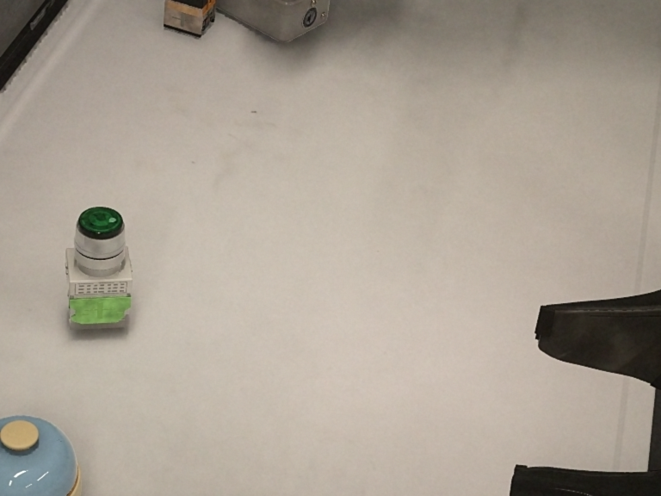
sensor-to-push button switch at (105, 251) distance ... 84.5cm
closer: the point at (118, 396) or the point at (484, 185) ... The point at (118, 396)
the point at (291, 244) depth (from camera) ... 97.6cm
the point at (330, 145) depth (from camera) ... 106.4cm
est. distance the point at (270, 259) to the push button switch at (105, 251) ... 14.5cm
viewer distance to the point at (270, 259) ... 96.2cm
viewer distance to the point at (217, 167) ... 102.9cm
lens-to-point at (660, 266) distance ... 100.1cm
